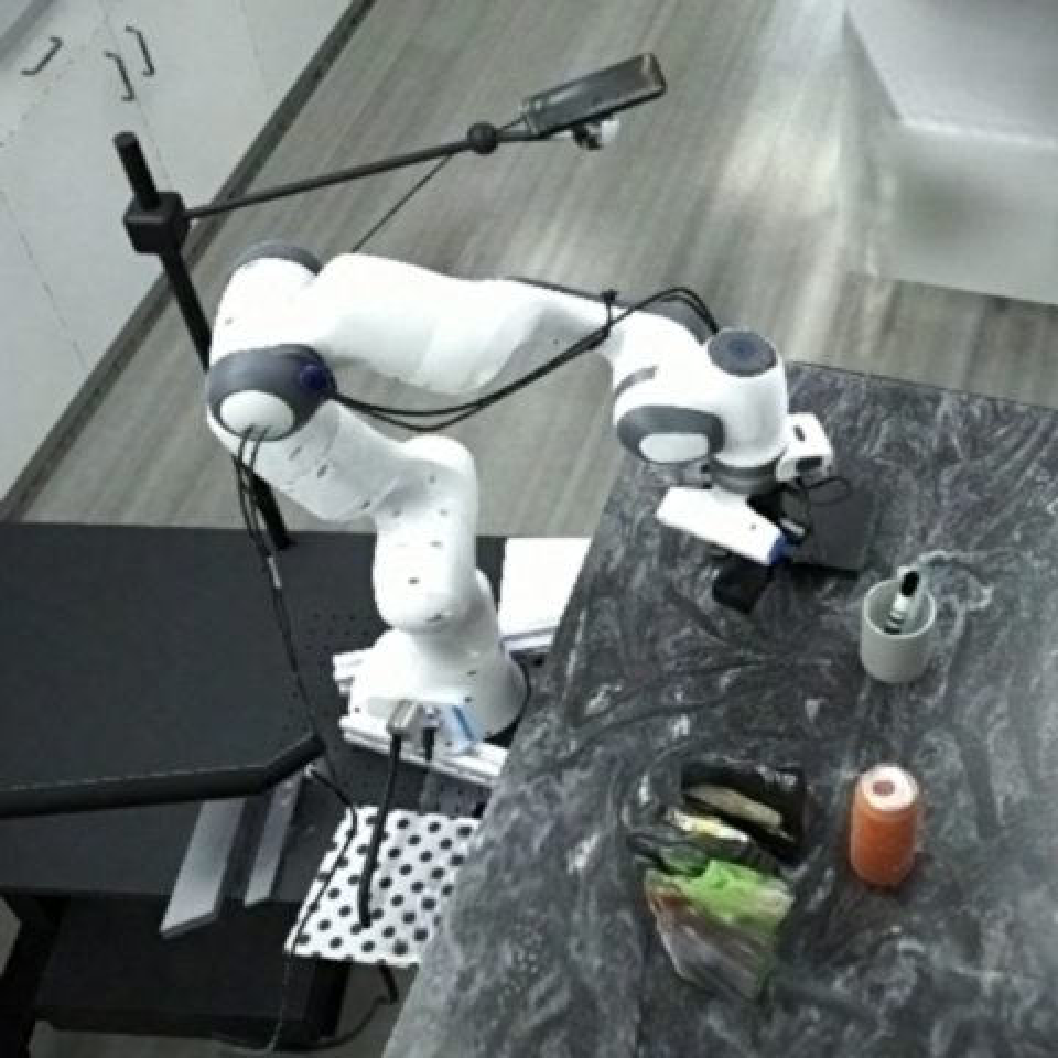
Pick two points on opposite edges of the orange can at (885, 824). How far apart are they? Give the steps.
Real span ≈ 6.4 cm
Edge pixels: (853, 821), (916, 827)
Apparent span = √((916 − 853)² + (827 − 821)²) = 63 px
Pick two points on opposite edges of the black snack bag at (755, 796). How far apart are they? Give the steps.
Real span ≈ 15.2 cm
Edge pixels: (681, 771), (812, 815)
Apparent span = √((812 − 681)² + (815 − 771)²) = 138 px
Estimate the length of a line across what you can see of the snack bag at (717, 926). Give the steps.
Real span ≈ 13.8 cm
Edge pixels: (650, 904), (778, 947)
Apparent span = √((778 − 650)² + (947 − 904)²) = 135 px
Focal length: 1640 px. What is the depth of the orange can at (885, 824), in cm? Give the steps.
Depth = focal length × real span ÷ apparent span = 1640 × 6.4 ÷ 63 = 166.6 cm
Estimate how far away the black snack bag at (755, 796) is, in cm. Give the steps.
Depth = focal length × real span ÷ apparent span = 1640 × 15.2 ÷ 138 = 180.6 cm
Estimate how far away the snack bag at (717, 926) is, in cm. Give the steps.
Depth = focal length × real span ÷ apparent span = 1640 × 13.8 ÷ 135 = 167.6 cm
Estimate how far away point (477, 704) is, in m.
2.025
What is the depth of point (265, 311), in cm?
155.8
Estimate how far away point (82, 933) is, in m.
2.548
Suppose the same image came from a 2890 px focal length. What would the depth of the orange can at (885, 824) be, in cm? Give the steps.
Depth = focal length × real span ÷ apparent span = 2890 × 6.4 ÷ 63 = 293.6 cm
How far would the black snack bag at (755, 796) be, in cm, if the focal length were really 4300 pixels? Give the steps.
Depth = focal length × real span ÷ apparent span = 4300 × 15.2 ÷ 138 = 473.6 cm
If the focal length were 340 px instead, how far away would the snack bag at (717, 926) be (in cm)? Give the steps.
Depth = focal length × real span ÷ apparent span = 340 × 13.8 ÷ 135 = 34.8 cm
